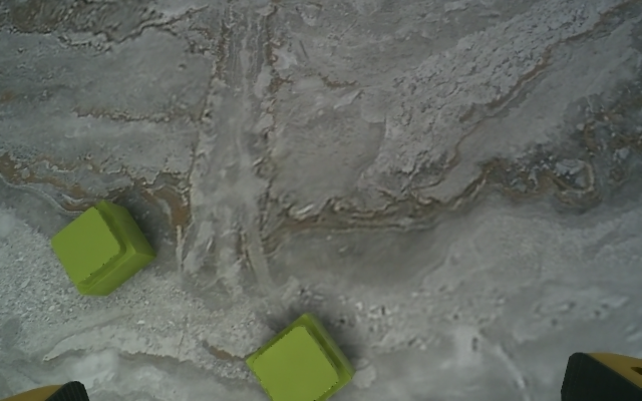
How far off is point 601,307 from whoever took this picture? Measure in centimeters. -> Approx. 19.3 centimeters
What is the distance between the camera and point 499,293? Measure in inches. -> Approx. 7.9 inches
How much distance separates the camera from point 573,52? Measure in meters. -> Approx. 0.218 meters
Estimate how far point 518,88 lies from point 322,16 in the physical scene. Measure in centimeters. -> Approx. 10.4 centimeters
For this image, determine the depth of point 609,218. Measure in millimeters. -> Approx. 200 millimeters
